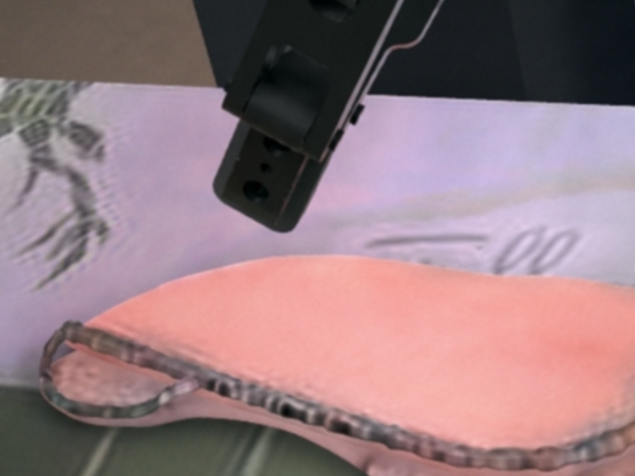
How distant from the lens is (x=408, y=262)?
0.696 m

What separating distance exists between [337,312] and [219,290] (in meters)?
0.040

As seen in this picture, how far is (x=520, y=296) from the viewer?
0.671m

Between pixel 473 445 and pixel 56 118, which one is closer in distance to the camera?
pixel 473 445

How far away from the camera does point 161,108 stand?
0.809 meters

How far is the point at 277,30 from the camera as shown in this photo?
48.1 cm

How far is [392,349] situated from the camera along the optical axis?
664 millimetres

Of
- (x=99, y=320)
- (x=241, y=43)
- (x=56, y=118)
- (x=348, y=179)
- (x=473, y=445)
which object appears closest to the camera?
(x=473, y=445)

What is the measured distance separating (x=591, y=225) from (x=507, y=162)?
4.5 centimetres

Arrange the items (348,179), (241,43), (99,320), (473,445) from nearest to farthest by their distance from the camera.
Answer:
(473,445)
(99,320)
(348,179)
(241,43)

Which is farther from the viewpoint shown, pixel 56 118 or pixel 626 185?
pixel 56 118

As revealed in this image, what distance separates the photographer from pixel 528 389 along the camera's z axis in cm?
64.0

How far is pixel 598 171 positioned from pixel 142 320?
152 millimetres

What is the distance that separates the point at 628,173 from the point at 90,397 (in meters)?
0.182

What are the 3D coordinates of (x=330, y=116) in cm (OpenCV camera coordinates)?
(0.3, -2.5, 48.7)

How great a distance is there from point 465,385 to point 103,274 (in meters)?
0.149

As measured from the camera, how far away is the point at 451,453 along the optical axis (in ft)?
2.044

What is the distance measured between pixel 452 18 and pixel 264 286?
0.253m

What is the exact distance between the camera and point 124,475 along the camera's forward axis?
0.670m

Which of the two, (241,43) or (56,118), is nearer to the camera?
(56,118)

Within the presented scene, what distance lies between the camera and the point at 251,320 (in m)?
0.687

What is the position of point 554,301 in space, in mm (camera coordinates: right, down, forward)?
(68, 18, 666)

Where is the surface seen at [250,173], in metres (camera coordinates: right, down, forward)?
(-0.015, -0.015, 0.529)
